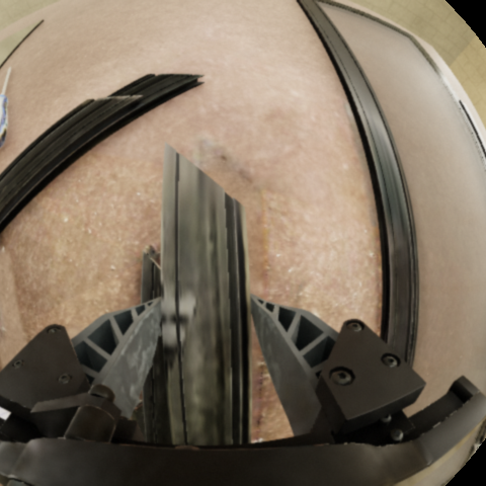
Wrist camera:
In the photo, does the blue grey screwdriver appear to the left of the hand?
yep
In the photo, does the black profile located at x=110, y=112 appear to the left of the hand?
yep
Tell me how much farther the gripper must advance to line up with the black profile located at x=110, y=112. In centimetres, please. Roughly is fine.
I'd say 8 centimeters.
In the picture from the camera on the wrist, what's the up/down difference between the black profile located at x=110, y=112 and the gripper's direction line, in centimetres? Roughly is fine.
Estimate: 14 centimeters up.
